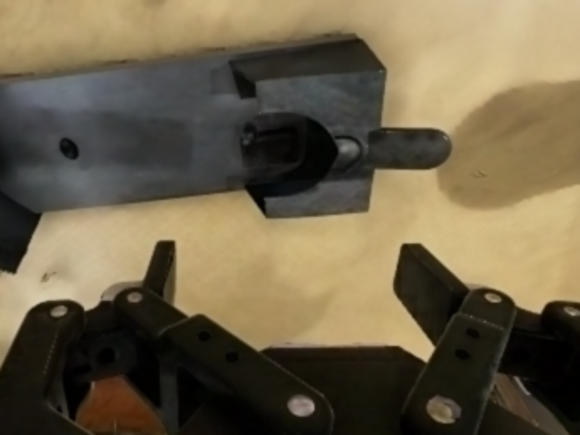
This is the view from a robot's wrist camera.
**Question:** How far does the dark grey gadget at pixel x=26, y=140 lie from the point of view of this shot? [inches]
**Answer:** 9.9 inches

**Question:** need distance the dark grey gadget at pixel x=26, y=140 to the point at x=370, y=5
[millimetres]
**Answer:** 225 millimetres

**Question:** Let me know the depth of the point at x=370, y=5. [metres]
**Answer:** 0.256 metres

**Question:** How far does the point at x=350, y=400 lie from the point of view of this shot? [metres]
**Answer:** 0.086 metres

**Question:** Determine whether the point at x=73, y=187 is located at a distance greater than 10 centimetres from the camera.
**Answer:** Yes

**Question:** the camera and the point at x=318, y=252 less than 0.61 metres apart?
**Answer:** Yes

